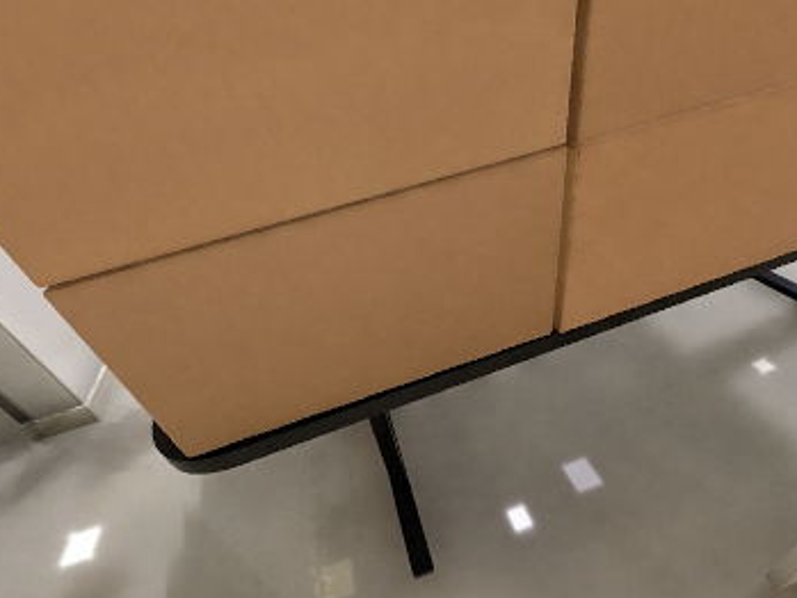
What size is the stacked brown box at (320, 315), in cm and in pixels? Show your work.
Real size ≈ 36.0 cm
Opposite edges: (112, 373), (559, 249)
Size in the image = √((559 - 112)² + (373 - 249)²) = 464 px
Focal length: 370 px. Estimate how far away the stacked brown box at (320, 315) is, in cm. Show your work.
Distance from the camera = focal length · real size / size in the image = 370 · 36.0 / 464 = 28.7 cm
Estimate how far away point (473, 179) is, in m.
0.264
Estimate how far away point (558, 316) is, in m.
0.365
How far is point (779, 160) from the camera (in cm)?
32.9
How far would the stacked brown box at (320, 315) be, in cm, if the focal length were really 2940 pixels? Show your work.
Distance from the camera = focal length · real size / size in the image = 2940 · 36.0 / 464 = 228.1 cm
